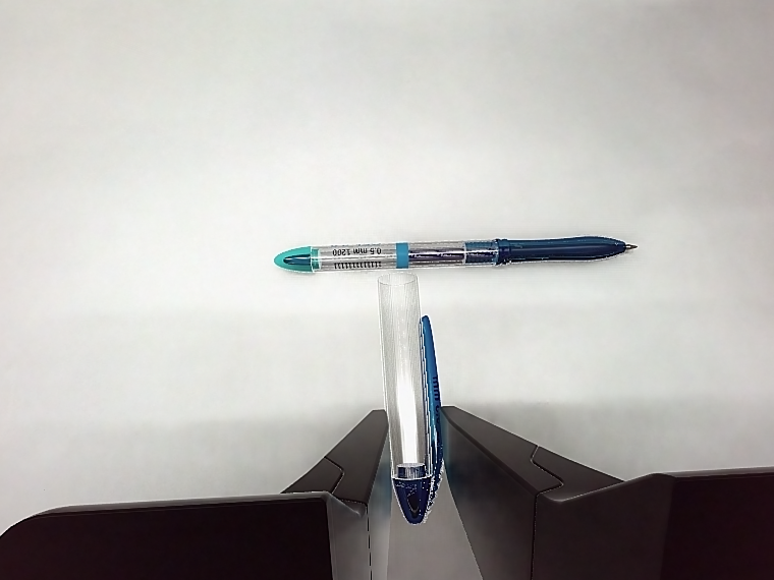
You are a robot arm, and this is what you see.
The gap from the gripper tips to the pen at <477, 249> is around 0.074 m.
